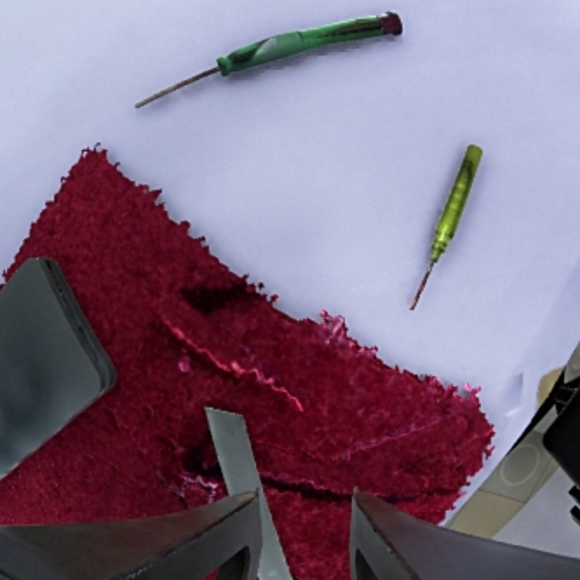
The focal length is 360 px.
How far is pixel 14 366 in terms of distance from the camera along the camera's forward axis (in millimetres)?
136

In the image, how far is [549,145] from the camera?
14.4 centimetres

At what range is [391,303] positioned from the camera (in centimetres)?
14.6

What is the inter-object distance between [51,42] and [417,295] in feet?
0.907

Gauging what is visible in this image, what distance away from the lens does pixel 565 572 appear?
1.9 cm

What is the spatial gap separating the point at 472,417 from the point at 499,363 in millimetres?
28

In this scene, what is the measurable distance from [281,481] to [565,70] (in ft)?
0.920

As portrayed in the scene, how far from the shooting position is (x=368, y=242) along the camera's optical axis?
14.8 cm

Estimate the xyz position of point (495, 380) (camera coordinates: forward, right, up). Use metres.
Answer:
(0.142, 0.093, -0.044)

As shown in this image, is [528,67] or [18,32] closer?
[528,67]

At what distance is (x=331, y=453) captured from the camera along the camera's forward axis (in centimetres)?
14.0

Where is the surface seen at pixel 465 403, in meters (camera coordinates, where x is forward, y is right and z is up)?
(0.139, 0.076, -0.051)

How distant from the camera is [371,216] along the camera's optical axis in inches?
5.83

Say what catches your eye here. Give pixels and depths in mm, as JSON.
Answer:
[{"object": "small yellow-green screwdriver", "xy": [446, 218], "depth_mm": 138}, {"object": "dark grey rounded slab", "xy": [11, 389], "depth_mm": 136}]

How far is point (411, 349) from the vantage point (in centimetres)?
14.5

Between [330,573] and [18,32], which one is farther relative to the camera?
[18,32]

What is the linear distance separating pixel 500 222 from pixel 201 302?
14.0cm
